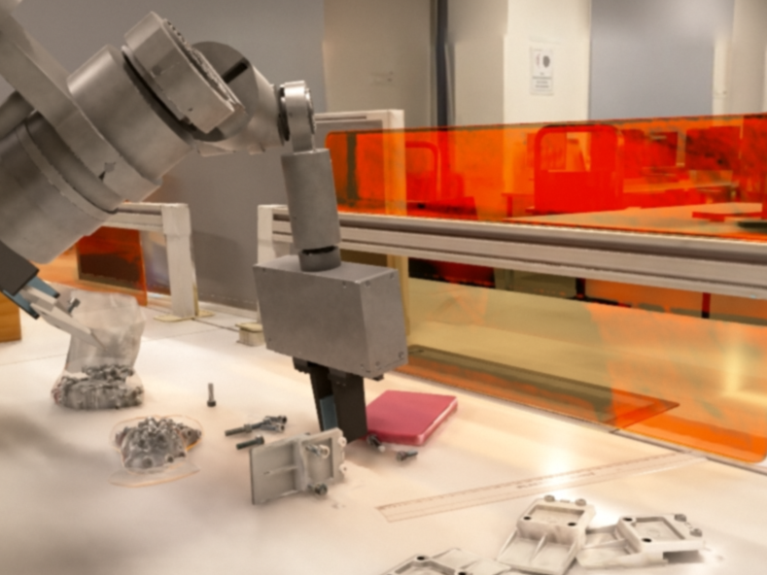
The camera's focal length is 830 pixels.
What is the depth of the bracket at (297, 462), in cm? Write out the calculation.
True size ≈ 4.7 cm
Edges: (294, 435), (301, 492)
Size in the image = √((301 - 294)² + (492 - 435)²) = 57 px
Distance from the camera = focal length · true size / size in the image = 830 · 4.7 / 57 = 68.4 cm
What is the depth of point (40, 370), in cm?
108.4
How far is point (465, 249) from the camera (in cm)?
92.4
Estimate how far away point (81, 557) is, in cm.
57.3
